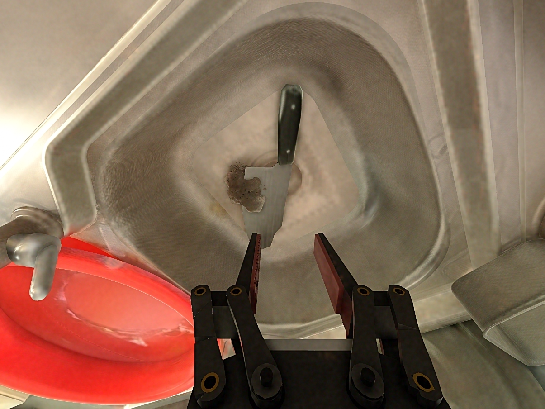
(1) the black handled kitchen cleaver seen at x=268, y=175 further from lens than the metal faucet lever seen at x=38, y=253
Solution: yep
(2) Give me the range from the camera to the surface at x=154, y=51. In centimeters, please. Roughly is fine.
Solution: 12 centimeters
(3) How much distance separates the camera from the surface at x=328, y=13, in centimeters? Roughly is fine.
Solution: 13 centimeters
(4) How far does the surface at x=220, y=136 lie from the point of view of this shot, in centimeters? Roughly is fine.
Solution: 31 centimeters
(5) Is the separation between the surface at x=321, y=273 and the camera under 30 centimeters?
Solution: yep
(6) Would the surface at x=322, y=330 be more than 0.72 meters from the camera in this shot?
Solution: nope
